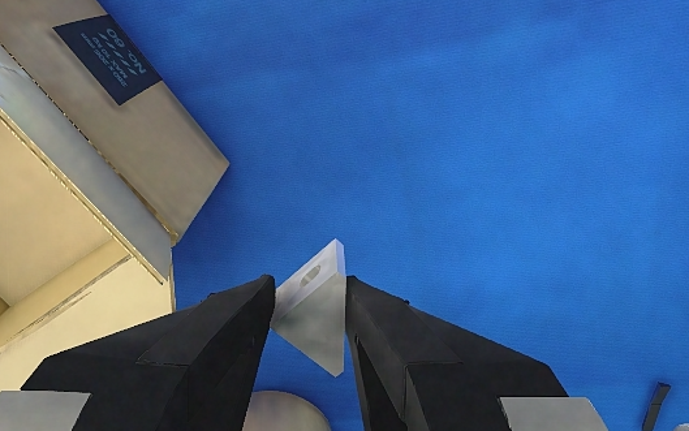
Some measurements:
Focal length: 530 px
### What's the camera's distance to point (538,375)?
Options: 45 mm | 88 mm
88 mm

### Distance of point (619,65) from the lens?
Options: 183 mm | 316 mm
316 mm

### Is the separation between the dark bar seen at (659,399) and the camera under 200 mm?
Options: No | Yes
No

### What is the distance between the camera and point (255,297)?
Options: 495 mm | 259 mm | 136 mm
136 mm

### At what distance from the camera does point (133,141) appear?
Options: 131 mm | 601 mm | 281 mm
281 mm

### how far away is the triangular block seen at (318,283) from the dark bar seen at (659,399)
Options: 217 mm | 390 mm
390 mm

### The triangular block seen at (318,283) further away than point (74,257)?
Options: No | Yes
No

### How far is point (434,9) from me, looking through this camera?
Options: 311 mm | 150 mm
311 mm

